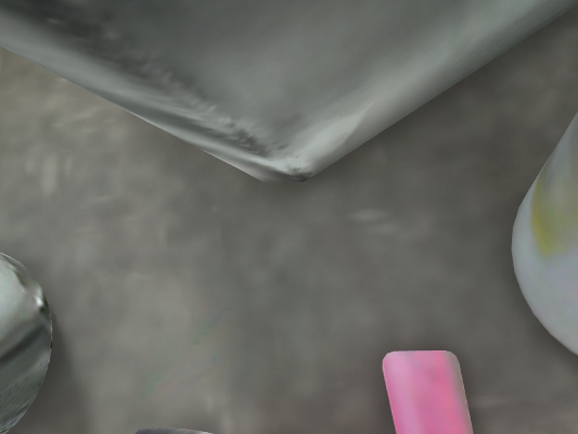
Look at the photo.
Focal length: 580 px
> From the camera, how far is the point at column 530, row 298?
6.8 inches
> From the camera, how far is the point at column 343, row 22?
4.9 inches
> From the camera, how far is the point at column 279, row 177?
7.6 inches
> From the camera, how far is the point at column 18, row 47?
3.7 inches
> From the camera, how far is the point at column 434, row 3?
5.4 inches
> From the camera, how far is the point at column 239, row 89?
4.9 inches
